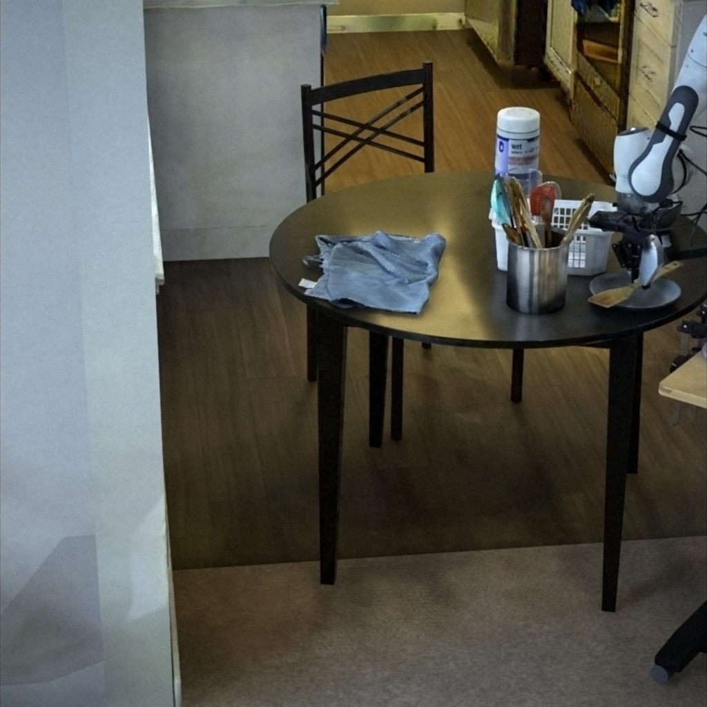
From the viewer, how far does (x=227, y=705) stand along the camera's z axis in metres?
4.057

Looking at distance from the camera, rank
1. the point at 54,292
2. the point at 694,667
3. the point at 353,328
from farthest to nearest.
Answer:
the point at 353,328 → the point at 694,667 → the point at 54,292

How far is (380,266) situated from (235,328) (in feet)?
5.269

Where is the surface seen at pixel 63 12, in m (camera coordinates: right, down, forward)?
(-0.518, -0.609, 3.354)

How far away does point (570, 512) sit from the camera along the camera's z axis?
4815 millimetres

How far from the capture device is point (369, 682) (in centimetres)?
413.8

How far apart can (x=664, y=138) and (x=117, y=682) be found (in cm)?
162.3

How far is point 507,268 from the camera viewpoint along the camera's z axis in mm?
4099

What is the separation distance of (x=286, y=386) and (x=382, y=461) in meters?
0.528

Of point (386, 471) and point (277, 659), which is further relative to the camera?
point (386, 471)

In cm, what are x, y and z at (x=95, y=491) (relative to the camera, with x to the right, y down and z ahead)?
(-52.0, 27.9, 378.2)

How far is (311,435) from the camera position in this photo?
5.190 metres

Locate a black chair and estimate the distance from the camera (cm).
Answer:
[306, 108], 515.2 cm

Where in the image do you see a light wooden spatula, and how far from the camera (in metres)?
(615, 299), 4.076 metres

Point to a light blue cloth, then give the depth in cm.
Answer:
(364, 279), 422.2 cm

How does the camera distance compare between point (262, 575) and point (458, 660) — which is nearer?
point (458, 660)

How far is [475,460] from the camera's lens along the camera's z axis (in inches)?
199.43

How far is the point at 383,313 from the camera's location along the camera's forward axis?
4089 millimetres

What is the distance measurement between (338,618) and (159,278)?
3.123ft

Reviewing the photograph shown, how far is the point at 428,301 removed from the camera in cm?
415.1
